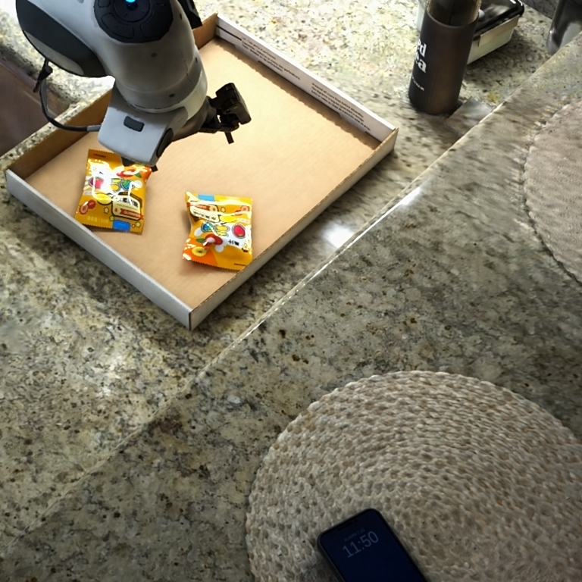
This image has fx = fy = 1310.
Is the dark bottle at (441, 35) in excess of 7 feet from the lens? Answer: no
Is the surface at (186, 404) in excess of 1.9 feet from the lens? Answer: yes
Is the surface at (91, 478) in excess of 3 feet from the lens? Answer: yes
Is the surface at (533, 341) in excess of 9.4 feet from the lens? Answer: no
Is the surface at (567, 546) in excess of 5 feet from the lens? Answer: no
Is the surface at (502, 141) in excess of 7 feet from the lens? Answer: no
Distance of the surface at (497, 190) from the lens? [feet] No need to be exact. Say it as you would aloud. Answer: five feet
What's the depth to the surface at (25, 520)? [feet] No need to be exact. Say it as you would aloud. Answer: five feet
